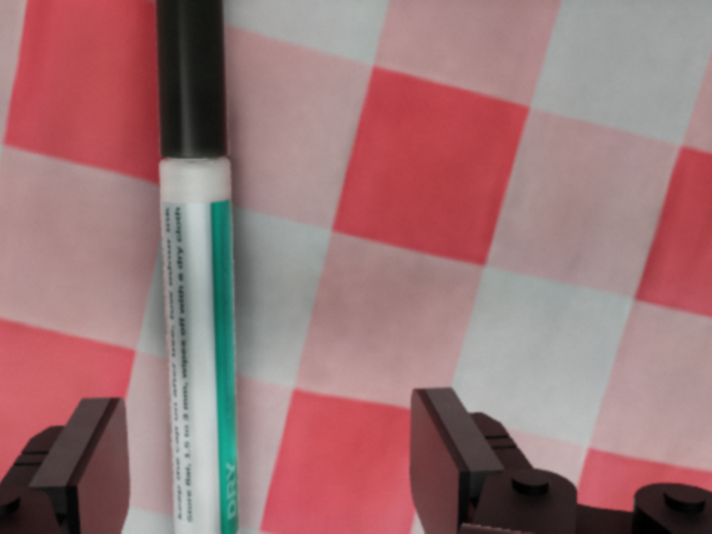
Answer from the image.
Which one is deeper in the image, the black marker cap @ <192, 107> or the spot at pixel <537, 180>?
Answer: The spot at pixel <537, 180> is deeper.
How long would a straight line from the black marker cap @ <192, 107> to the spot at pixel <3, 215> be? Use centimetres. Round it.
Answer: That's roughly 6 cm.
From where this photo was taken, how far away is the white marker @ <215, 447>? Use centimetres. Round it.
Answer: Approximately 20 cm.
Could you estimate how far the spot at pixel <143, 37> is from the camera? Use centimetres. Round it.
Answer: Close to 19 cm.
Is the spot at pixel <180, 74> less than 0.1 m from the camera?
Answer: No.
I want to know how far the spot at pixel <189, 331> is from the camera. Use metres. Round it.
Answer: I'd say 0.20 m.
